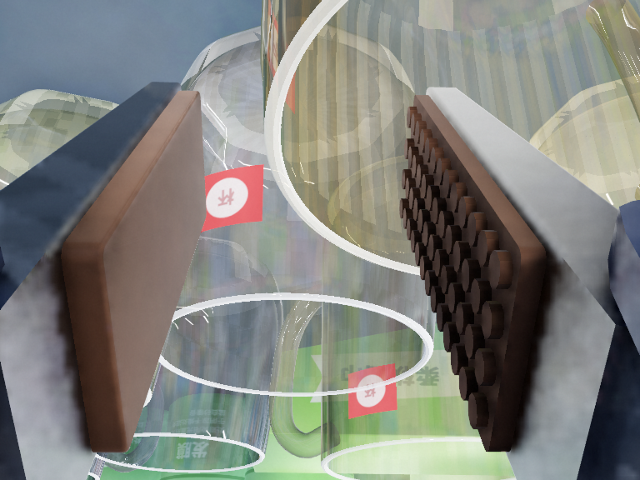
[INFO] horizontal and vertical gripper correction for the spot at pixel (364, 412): 0.018 m to the right / 0.103 m down
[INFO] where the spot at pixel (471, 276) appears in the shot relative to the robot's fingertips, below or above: below
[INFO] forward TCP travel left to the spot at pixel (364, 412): 0.066 m
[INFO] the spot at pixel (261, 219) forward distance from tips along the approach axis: 0.041 m
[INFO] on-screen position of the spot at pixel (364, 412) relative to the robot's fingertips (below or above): below
